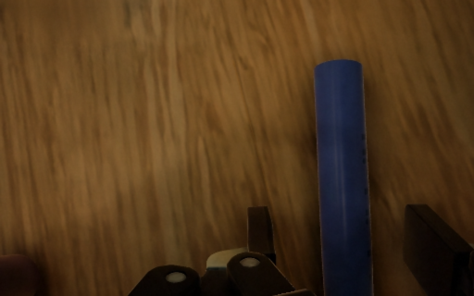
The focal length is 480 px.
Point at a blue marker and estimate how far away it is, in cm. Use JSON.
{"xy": [331, 144], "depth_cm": 17.1}
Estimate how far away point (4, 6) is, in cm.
20.0
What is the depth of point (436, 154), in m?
0.187
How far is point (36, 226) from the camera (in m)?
0.183
